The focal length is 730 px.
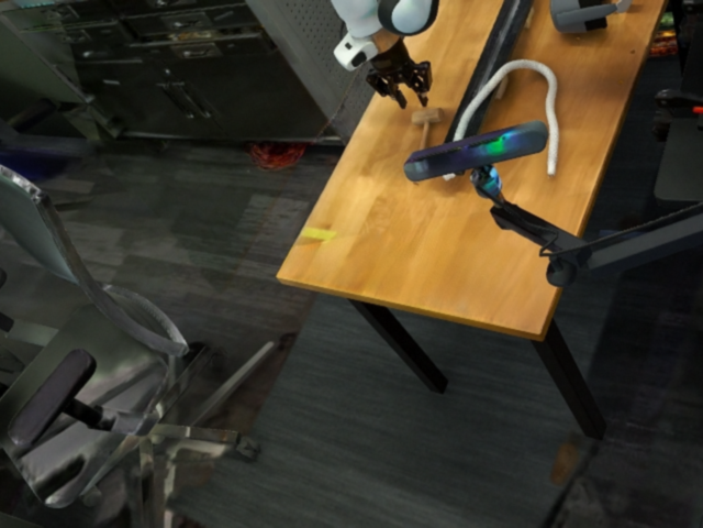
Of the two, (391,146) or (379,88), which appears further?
(391,146)

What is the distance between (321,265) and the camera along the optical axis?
1.535 metres

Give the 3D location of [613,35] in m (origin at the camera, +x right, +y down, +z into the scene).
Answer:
(0.542, -0.472, 1.512)

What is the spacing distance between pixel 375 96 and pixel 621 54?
56.1 cm

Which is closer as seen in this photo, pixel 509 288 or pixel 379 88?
pixel 509 288

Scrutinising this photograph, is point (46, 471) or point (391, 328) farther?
point (46, 471)

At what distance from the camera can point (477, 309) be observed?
1308 mm

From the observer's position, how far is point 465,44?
5.597ft

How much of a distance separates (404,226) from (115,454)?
54.16 inches

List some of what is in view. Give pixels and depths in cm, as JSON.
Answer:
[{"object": "white rope", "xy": [549, 97], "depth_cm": 147.4}, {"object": "wooden mallet", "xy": [426, 121], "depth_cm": 159.6}, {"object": "chair", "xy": [93, 365], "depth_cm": 171.8}]

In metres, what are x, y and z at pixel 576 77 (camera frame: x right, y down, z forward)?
(0.460, -0.381, 1.497)

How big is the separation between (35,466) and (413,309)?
3.973ft

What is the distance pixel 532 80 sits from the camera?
1548 mm

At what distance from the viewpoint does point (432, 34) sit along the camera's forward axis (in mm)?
1780

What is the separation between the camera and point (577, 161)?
54.46 inches

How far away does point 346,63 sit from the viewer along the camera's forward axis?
1.366 m

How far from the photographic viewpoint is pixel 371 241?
59.38 inches

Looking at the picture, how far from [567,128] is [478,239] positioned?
290 mm
